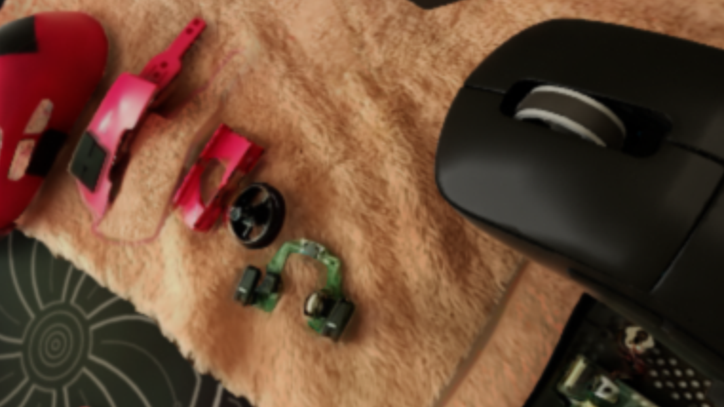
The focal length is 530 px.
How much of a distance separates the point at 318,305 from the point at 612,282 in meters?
0.09

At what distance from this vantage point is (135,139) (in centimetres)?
21.2

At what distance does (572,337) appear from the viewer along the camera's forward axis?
0.16m

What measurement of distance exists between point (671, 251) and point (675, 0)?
126 millimetres

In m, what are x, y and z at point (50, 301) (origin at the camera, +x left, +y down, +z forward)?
(0.130, 0.040, 0.213)

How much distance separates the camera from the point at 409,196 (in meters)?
0.18

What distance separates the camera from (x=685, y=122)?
10.6 centimetres

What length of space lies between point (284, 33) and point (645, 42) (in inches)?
5.49

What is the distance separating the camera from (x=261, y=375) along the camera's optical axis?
183 millimetres

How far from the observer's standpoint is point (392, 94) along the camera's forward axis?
19.4cm

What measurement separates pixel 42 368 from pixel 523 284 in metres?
0.19

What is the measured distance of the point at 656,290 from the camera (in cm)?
10.5

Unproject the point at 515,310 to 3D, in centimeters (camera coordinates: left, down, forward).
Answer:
(-4.7, 3.3, 17.1)

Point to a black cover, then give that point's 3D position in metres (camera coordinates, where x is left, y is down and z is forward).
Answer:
[605, 61], at (-0.053, -0.032, 0.119)

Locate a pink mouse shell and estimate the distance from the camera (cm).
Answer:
(8, 67), 20.4 cm

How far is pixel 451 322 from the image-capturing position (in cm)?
17.3

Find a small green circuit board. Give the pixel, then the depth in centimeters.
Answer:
(333,309), 17.4 centimeters

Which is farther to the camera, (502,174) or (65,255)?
(65,255)

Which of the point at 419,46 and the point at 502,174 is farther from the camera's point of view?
the point at 419,46

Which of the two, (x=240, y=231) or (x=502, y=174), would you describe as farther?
(x=240, y=231)
